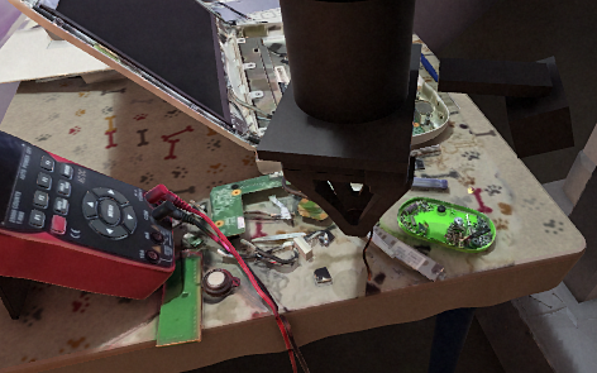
Report the depth value at pixel (254, 312). A rough figure will do. Spell it out.
Answer: Thirty centimetres
Find the distance between the small round speaker at (216, 285) and the camera. A rough figure will do. Spell it out.
Answer: Thirty-one centimetres
At what distance from the camera does the green circuit board at (180, 309) appear? A rough figure will do. Spell it out.
Answer: Thirty centimetres
Measured from the camera, is pixel (63, 363) farther than the green tray at (426, 215)? Reply YES or NO.
Answer: NO
Which one is closer to the lens, pixel (334, 268) or pixel (407, 372), in this image?
Answer: Pixel (334, 268)
quick check: pixel (253, 162) or pixel (321, 254) closer to cam?
Answer: Pixel (321, 254)
Estimate how far from the lens pixel (402, 278) is. A rough figure will do. Spell it out.
Answer: Thirty centimetres
